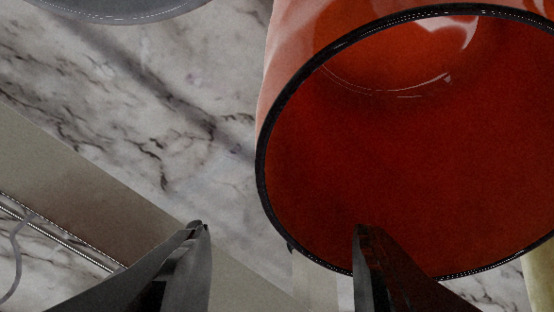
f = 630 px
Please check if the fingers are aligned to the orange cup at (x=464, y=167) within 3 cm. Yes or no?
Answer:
no
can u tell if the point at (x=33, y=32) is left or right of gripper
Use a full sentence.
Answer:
For alignment with the point at (x=33, y=32), the direction of travel is left.
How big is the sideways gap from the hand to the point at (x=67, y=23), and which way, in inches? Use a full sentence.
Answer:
The side offset from the fingertips to the point at (x=67, y=23) works out to 3.3 in left.
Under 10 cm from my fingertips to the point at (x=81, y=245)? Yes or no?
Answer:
no
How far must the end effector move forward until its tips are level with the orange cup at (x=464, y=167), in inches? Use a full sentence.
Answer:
The axial distance from the jaws to the orange cup at (x=464, y=167) is 2.0 in.
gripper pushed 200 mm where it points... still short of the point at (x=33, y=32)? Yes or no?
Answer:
no
